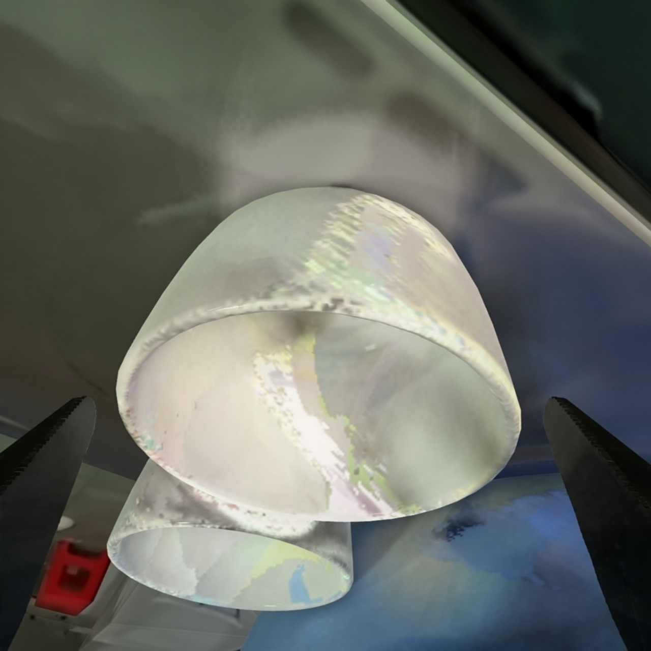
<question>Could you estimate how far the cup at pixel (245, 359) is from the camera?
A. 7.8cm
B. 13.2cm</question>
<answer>B</answer>
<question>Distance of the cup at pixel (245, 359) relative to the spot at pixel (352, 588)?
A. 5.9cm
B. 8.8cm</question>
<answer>B</answer>
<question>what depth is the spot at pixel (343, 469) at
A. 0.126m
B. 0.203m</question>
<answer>A</answer>
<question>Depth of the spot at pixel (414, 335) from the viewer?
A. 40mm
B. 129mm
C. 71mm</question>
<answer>B</answer>
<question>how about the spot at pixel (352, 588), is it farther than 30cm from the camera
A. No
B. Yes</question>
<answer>A</answer>
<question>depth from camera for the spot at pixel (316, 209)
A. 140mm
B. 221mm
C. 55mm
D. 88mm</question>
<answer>D</answer>
